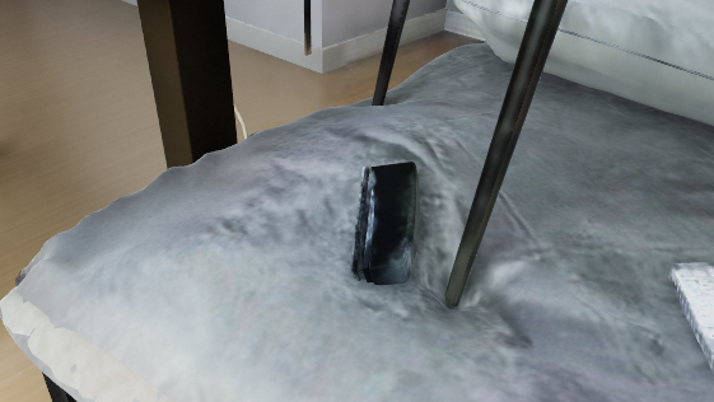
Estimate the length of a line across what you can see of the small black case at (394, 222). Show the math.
Real size ~ 6.4 cm
Endpoints: (356, 218), (418, 226)
Size in pixels = sqrt((418 - 356)**2 + (226 - 218)**2) = 63 px
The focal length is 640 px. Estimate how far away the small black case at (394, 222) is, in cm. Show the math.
Distance = focal length * real size / size in pixels = 640 * 6.4 / 63 = 65.0 cm
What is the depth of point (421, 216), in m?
0.68
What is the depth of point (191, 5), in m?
0.86
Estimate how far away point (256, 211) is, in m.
0.69
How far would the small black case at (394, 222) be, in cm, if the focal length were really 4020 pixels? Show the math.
Distance = focal length * real size / size in pixels = 4020 * 6.4 / 63 = 408.4 cm
